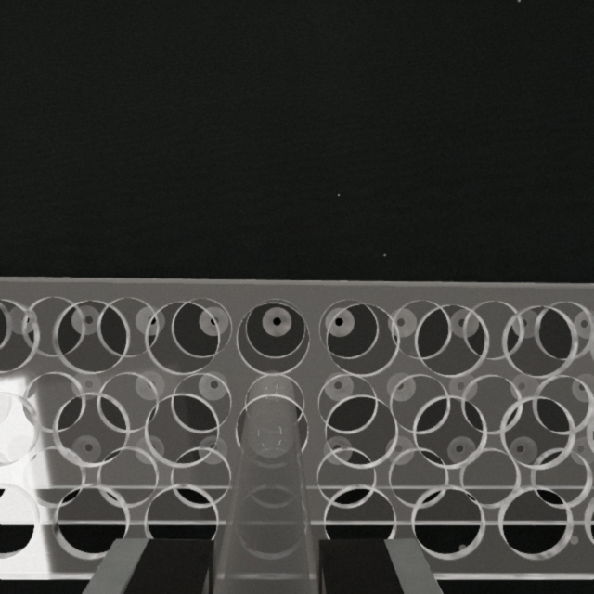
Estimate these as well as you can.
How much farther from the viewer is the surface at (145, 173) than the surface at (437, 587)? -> 0.150 metres behind.
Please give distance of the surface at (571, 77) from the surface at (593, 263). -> Around 0.074 metres.
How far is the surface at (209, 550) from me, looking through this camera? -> 0.079 metres, roughly.
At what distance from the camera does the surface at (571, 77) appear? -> The camera is 0.223 metres from the surface at (571, 77).
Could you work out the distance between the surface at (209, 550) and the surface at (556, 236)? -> Estimated: 0.195 metres.
